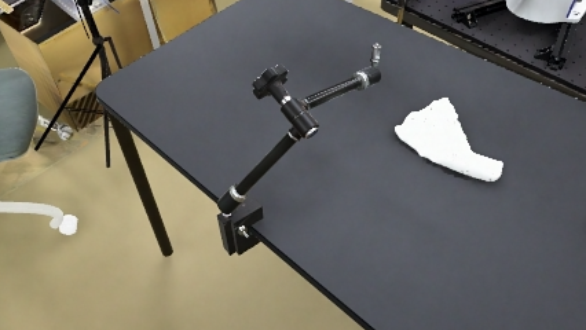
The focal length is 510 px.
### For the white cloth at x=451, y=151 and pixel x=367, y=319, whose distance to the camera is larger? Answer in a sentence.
It would be the white cloth at x=451, y=151.

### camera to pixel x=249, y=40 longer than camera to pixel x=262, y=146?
yes

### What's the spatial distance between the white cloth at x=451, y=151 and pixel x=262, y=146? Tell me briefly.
~14.3 in

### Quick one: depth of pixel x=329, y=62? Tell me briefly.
About 48.2 in.

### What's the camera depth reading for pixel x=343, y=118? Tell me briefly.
Around 43.2 in.

